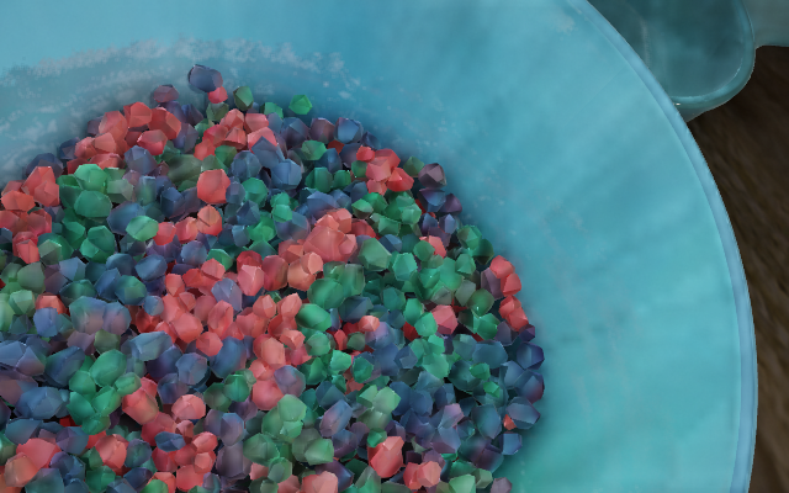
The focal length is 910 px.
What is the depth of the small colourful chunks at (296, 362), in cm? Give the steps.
Actual size ≈ 3.4 cm
Opposite edges: (261, 429), (340, 283)
Apparent size = √((340 - 261)² + (429 - 283)²) = 166 px
Distance = focal length × actual size / apparent size = 910 × 3.4 / 166 = 18.6 cm
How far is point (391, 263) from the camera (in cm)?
19.5
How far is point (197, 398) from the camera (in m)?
0.18
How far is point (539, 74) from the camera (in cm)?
18.3
